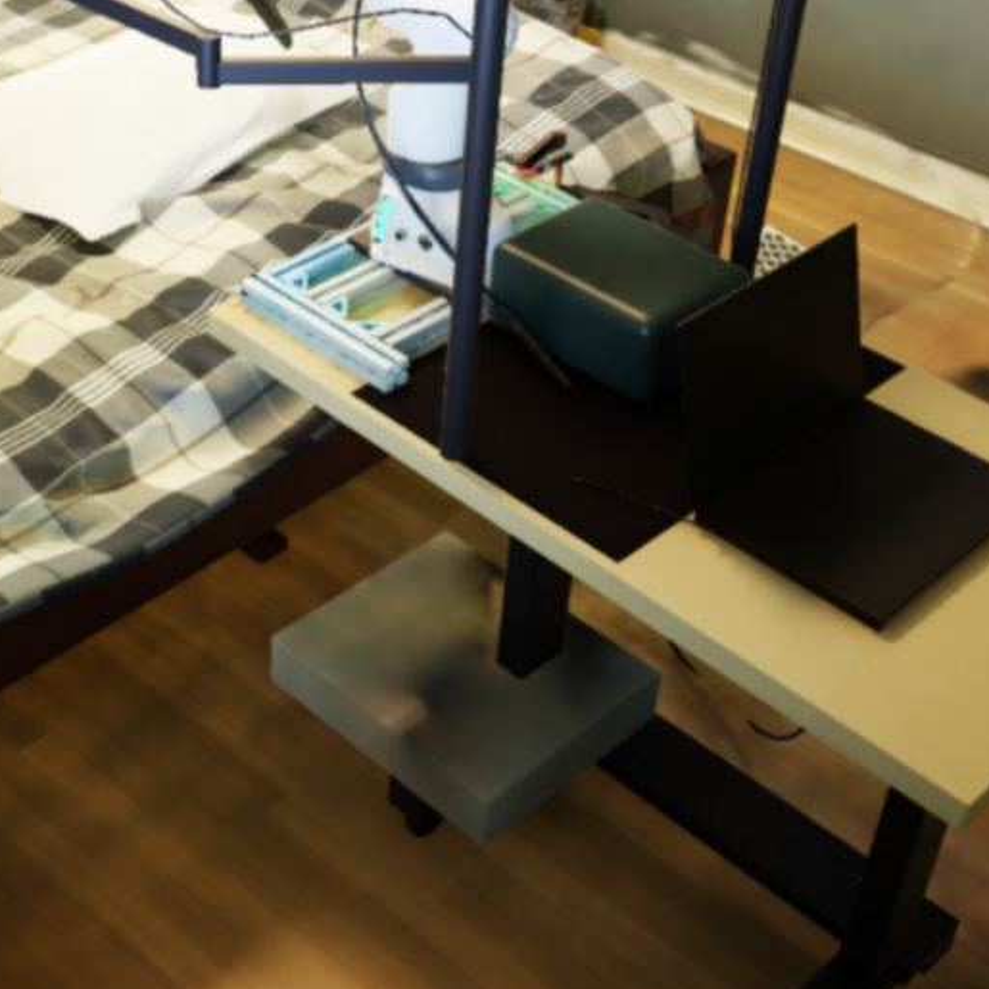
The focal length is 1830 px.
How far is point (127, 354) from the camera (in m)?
2.498
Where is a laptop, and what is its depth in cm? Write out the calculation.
Pixel: (903, 498)
Opposite edges: (722, 297), (929, 591)
Size in the image = √((929 - 722)² + (591 - 297)²) = 360 px
Actual size ≈ 39.1 cm
Distance from the camera = focal length · actual size / size in the image = 1830 · 39.1 / 360 = 198.8 cm
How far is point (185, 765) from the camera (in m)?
2.736
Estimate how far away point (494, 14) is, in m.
1.832
